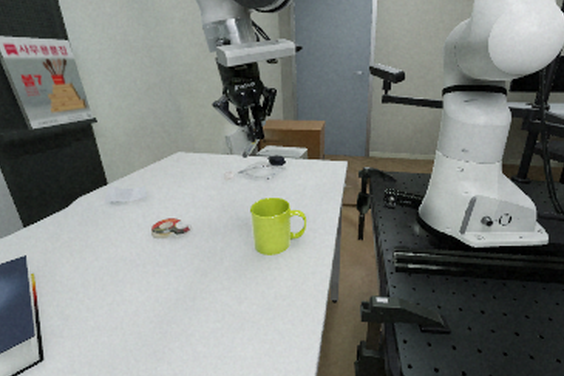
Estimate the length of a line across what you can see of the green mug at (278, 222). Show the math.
True span ≈ 12.0 cm
Opposite edges: (278, 198), (278, 253)
Apparent span = 253 - 198 = 55 px
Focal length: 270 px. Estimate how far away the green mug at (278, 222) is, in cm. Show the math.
Depth = focal length × true span / apparent span = 270 × 12.0 / 55 = 58.9 cm
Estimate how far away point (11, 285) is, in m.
0.43
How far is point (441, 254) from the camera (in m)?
0.46
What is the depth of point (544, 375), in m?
0.30
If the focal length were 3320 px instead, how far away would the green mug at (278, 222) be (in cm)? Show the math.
Depth = focal length × true span / apparent span = 3320 × 12.0 / 55 = 724.4 cm
